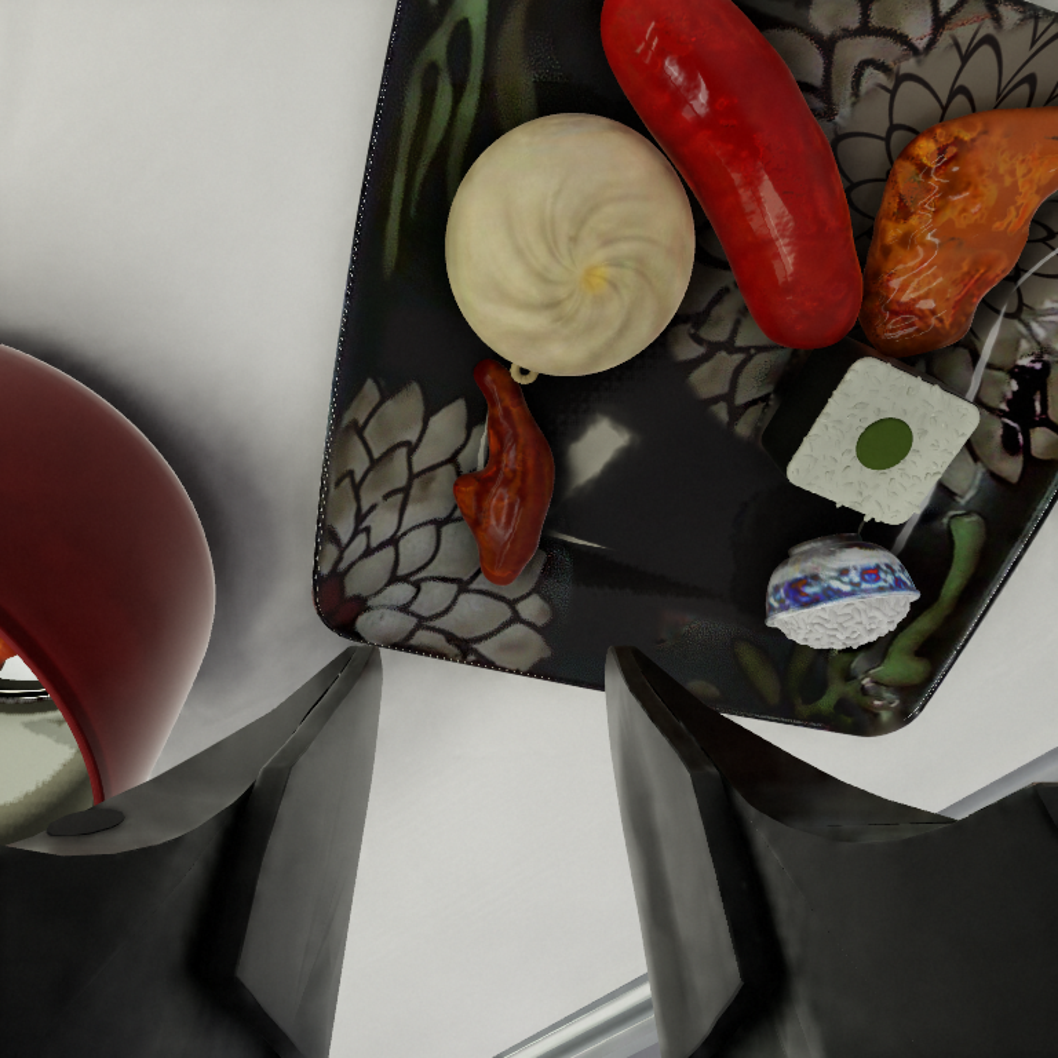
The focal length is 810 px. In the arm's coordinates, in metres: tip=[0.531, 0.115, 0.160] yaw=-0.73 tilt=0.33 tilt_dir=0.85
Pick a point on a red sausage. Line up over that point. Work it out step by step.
Red sausage: at (777, 156)
Where the gripper would land: (492, 447)
Offset right in the image ≈ 0.062 m
Offset up in the image ≈ 0.075 m
Image right, in the arm's axes = (cos(yaw), sin(yaw)) = (cos(-0.73), sin(-0.73)) = (0.745, -0.667)
Image up, in the arm's axes = (-sin(yaw), cos(yaw)) = (0.667, 0.745)
Move = offset right × image right + offset up × image up = 0.062 × (0.745, -0.667) + 0.075 × (0.667, 0.745) = (0.096, 0.015) m
Goal = tip + move = (0.531, 0.115) + (0.096, 0.015) = (0.627, 0.130) m
Distance to move = √(0.096² + 0.015²) = 0.097 m
Lined up already (within 0.02 m)? 0.097 ≥ 0.02, so no
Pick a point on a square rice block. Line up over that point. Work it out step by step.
Square rice block: at (893, 441)
Where the gripper would land: (492, 447)
Offset right in the image ≈ 0.104 m
Offset up in the image ≈ 0.008 m
Image right, in the arm's axes = (cos(yaw), sin(yaw)) = (cos(-0.73), sin(-0.73)) = (0.745, -0.667)
Image up, in the arm's axes = (-sin(yaw), cos(yaw)) = (0.667, 0.745)
Move = offset right × image right + offset up × image up = 0.104 × (0.745, -0.667) + 0.008 × (0.667, 0.745) = (0.083, -0.063) m
Goal = tip + move = (0.531, 0.115) + (0.083, -0.063) = (0.614, 0.052) m
Distance to move = √(0.083² + (-0.063)²) = 0.104 m
Lined up already (within 0.02 m)? 0.104 ≥ 0.02, so no
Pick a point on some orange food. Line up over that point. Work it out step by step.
Orange food: at (973, 241)
Where the gripper would land: (492, 447)
Offset right in the image ≈ 0.116 m
Offset up in the image ≈ 0.057 m
Image right, in the arm's axes = (cos(yaw), sin(yaw)) = (cos(-0.73), sin(-0.73)) = (0.745, -0.667)
Image up, in the arm's axes = (-sin(yaw), cos(yaw)) = (0.667, 0.745)
Move = offset right × image right + offset up × image up = 0.116 × (0.745, -0.667) + 0.057 × (0.667, 0.745) = (0.124, -0.035) m
Goal = tip + move = (0.531, 0.115) + (0.124, -0.035) = (0.655, 0.080) m
Distance to move = √(0.124² + (-0.035)²) = 0.129 m
Lined up already (within 0.02 m)? 0.129 ≥ 0.02, so no
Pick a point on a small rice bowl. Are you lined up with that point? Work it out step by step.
Small rice bowl: at (813, 598)
Where the gripper would land: (492, 447)
Offset right in the image ≈ 0.088 m
Offset up in the image ≈ -0.035 m
Image right, in the arm's axes = (cos(yaw), sin(yaw)) = (cos(-0.73), sin(-0.73)) = (0.745, -0.667)
Image up, in the arm's axes = (-sin(yaw), cos(yaw)) = (0.667, 0.745)
Move = offset right × image right + offset up × image up = 0.088 × (0.745, -0.667) + (-0.035) × (0.667, 0.745) = (0.042, -0.085) m
Goal = tip + move = (0.531, 0.115) + (0.042, -0.085) = (0.573, 0.030) m
Distance to move = √(0.042² + (-0.085)²) = 0.095 m
Lined up (within 0.02 m)? 0.095 ≥ 0.02, so no
